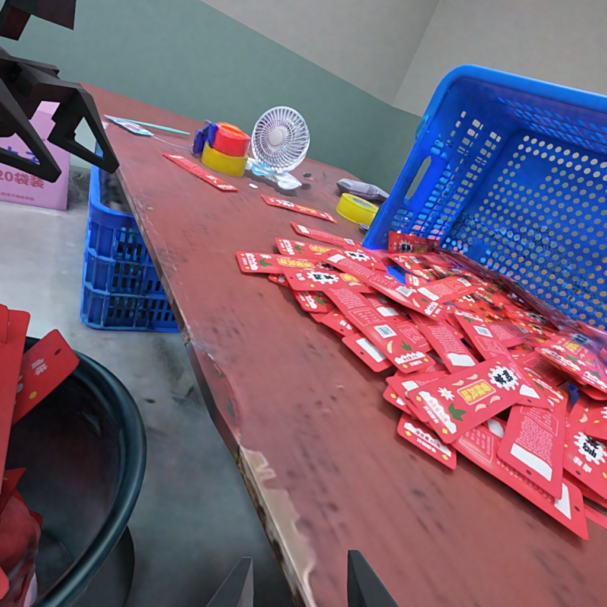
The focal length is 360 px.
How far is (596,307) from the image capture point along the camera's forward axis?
0.795m

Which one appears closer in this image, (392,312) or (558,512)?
(558,512)

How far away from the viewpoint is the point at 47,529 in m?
0.429

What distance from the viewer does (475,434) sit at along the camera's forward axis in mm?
408

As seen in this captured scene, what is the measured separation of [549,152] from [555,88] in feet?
1.122

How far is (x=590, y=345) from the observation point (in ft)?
2.089

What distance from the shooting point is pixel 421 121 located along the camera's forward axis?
2.413ft

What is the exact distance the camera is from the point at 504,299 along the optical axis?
2.557ft

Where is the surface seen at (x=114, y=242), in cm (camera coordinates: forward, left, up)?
(79.4, 41.8, 13.4)

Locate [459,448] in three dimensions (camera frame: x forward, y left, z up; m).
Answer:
(0.390, -0.170, -0.157)

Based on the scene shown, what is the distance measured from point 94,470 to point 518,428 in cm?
47.0

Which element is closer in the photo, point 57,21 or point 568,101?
point 57,21

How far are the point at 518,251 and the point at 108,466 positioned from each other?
37.95 inches

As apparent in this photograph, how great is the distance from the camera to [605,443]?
0.457m

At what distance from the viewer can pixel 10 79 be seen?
1.058 ft

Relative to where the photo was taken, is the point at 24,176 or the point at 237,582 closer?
the point at 237,582

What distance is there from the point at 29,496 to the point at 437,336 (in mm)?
559
